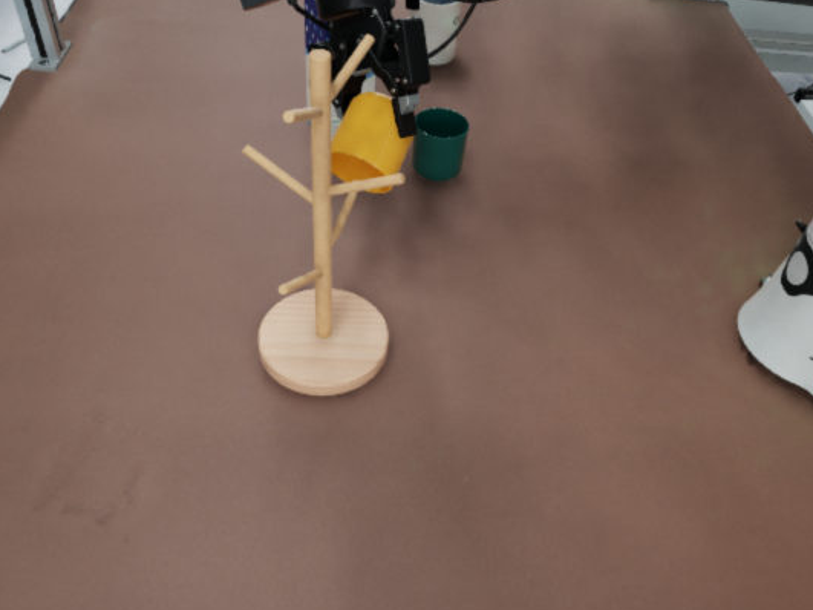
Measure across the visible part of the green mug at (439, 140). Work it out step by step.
Actual size ≈ 10.0 cm
Edge pixels: (435, 182), (443, 109)
Size in pixels = √((443 − 435)² + (182 − 109)²) = 73 px
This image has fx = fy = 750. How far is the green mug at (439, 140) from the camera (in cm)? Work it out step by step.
Distance = focal length × actual size ÷ size in pixels = 750 × 10.0 ÷ 73 = 102.7 cm
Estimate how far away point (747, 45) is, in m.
1.389
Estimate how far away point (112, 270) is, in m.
0.851
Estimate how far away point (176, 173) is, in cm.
98.2
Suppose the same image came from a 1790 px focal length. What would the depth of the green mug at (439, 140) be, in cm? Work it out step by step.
Distance = focal length × actual size ÷ size in pixels = 1790 × 10.0 ÷ 73 = 245.2 cm
